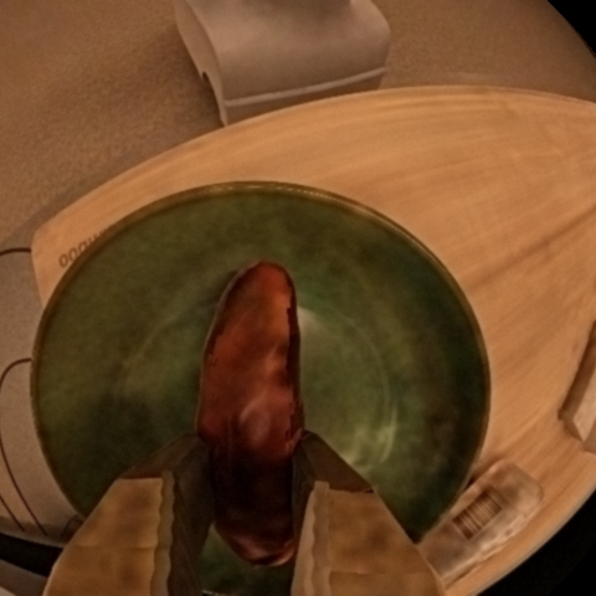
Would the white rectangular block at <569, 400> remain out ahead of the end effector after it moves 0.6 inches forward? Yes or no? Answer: yes
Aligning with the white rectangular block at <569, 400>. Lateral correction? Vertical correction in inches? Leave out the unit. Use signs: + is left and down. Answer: -11.5, +1.5
